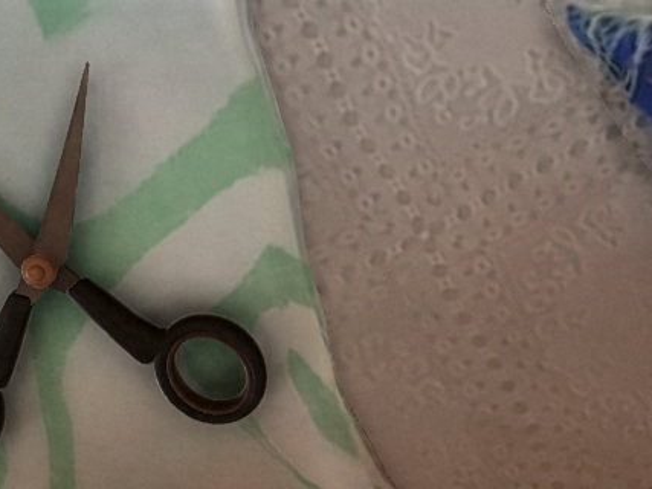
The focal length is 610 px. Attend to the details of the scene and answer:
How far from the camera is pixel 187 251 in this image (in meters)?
0.184

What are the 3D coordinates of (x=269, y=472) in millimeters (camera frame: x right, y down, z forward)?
(-19, 78, 206)

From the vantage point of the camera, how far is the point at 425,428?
0.206 m

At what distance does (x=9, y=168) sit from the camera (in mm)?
171

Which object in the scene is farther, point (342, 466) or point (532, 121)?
point (342, 466)

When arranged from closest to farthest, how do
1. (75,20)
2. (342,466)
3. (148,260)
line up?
(75,20), (148,260), (342,466)

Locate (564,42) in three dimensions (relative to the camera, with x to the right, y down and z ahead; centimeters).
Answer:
(6.8, -5.8, 17.6)

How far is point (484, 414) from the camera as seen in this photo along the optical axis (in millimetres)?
206

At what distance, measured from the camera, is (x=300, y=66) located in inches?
6.80

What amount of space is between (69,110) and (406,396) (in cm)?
13.7

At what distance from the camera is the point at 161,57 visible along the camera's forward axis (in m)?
0.167

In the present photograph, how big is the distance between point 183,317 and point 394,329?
0.219 feet

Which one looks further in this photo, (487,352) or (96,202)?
(487,352)

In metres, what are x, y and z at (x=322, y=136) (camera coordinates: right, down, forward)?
(-0.001, -0.032, 0.178)

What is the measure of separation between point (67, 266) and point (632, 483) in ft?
0.670

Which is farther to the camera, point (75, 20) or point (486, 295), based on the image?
point (486, 295)

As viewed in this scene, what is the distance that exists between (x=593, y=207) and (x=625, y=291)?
3.1cm

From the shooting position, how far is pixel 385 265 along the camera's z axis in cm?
19.0

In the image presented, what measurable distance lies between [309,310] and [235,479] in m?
0.066

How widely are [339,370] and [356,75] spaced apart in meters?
0.093

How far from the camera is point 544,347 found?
201mm

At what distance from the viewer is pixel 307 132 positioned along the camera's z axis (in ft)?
0.583

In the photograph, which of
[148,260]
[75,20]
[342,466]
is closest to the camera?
[75,20]
